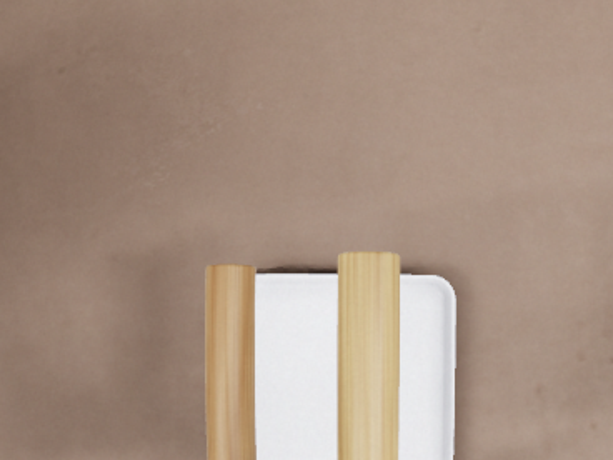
Input: depth of the surface at 169,44
Use millimeters. Return JSON.
Output: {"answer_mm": 308}
Input: Is the surface at 590,255 more distant from the camera than 600 millimeters? Return JSON.
Output: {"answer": false}
Input: Which is the more faraway one, the surface at 255,55 or the surface at 305,349? Return JSON.
Output: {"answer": "surface at 255,55"}
Input: Could you estimate how far the surface at 202,404 is from the camera, in millimeters? Return JSON.
Output: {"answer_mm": 270}
Input: depth of the surface at 150,129
Use millimeters. Return JSON.
Output: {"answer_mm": 300}
Input: Any idea how far the surface at 150,129 is from the surface at 590,255, in millimeters? Return JSON.
Output: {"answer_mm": 238}
Input: Using depth, how far is the surface at 305,349 from the surface at 500,55, in millimeters? Return JSON.
Output: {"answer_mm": 182}
